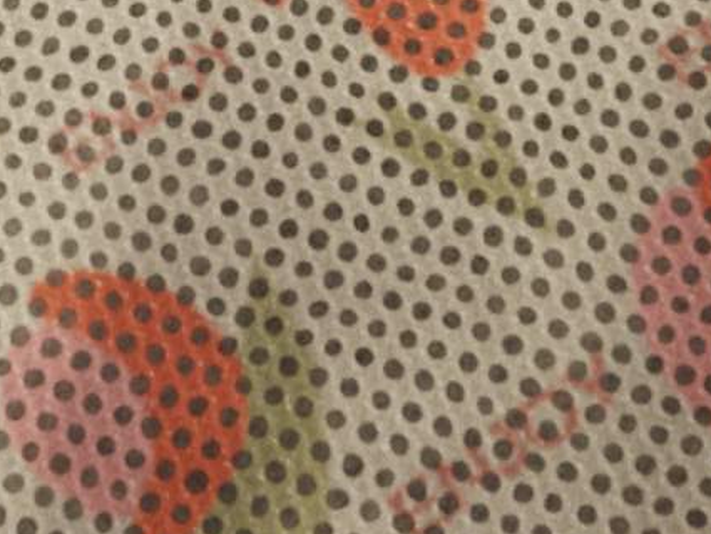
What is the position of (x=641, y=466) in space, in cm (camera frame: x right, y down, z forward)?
(2.9, 2.0, 12.8)

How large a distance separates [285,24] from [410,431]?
0.048 m

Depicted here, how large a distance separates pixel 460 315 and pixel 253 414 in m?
0.024

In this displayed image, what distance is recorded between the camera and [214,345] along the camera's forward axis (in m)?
0.134

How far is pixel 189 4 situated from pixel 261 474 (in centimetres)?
5.4

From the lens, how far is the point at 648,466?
12.8 centimetres

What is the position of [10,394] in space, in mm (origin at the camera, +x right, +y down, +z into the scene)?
(-35, 13, 134)

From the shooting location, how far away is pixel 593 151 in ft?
0.454

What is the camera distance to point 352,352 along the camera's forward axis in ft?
0.437

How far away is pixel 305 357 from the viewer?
5.25 inches

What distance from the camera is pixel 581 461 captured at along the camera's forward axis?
0.422 feet

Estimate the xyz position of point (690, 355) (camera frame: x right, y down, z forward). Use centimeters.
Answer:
(3.5, 0.9, 13.1)

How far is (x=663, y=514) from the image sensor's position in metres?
0.127

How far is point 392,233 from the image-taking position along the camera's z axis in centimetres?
13.7

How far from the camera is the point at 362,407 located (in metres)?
0.132

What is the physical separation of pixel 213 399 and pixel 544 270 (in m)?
0.037
